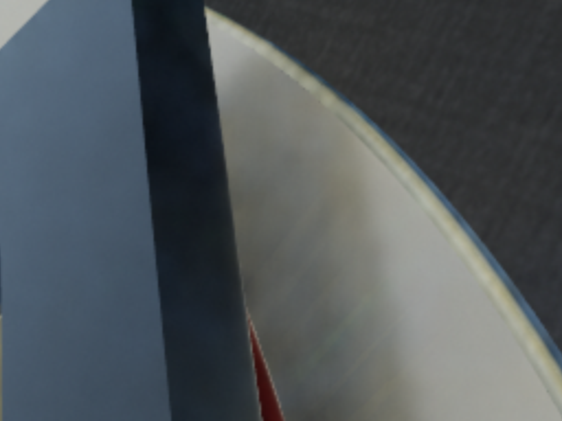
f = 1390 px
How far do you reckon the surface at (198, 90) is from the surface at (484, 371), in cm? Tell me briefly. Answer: About 8.3cm.
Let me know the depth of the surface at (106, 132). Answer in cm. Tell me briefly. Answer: About 27.9cm.
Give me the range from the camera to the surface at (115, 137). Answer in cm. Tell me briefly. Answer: 27.6cm, roughly.
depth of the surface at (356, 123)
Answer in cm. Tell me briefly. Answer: It's 31.3cm away.
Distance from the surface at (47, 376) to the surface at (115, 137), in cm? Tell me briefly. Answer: Looks like 5.0cm.
